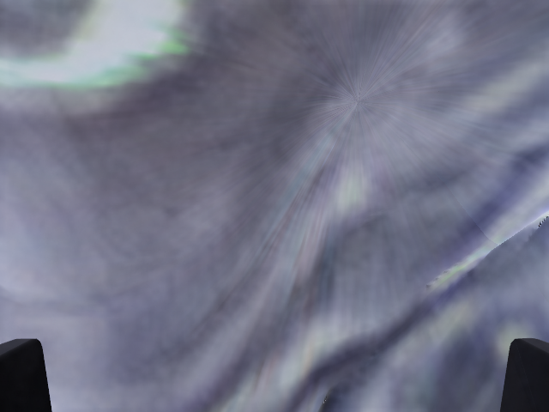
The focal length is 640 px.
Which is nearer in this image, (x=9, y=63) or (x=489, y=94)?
(x=9, y=63)

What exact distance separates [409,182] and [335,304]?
0.083 feet

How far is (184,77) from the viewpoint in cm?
7.7

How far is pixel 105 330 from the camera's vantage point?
0.098m

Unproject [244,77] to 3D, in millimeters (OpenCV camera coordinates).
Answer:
(-4, -17, 82)

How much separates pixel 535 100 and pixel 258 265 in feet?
0.166

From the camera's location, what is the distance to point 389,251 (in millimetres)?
116

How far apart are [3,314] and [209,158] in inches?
1.99

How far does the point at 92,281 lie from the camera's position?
3.61 inches

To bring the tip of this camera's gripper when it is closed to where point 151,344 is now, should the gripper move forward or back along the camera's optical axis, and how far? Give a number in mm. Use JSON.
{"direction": "forward", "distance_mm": 21}

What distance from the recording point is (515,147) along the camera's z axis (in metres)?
0.106

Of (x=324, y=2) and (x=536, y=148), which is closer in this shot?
(x=324, y=2)

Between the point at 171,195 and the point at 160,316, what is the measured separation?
0.022 m

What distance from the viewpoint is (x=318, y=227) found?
11.0 centimetres

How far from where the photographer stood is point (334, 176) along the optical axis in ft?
0.354

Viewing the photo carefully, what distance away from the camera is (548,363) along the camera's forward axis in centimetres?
6.4

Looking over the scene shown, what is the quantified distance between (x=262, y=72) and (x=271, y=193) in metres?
0.020

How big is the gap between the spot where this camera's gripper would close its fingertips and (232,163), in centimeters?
3.0

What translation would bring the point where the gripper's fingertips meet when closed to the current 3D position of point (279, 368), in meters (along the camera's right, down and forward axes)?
(0.001, 0.006, 0.032)

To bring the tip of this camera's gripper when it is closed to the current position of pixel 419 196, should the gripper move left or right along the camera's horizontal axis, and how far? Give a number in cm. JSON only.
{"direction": "right", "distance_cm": 2.6}

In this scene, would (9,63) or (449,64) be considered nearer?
(9,63)

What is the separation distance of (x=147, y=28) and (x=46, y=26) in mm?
11

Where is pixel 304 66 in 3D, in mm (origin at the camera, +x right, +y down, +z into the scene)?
(4, -19, 89)

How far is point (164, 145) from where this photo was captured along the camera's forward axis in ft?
0.263

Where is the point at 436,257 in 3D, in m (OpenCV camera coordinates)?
(0.029, 0.009, 0.114)
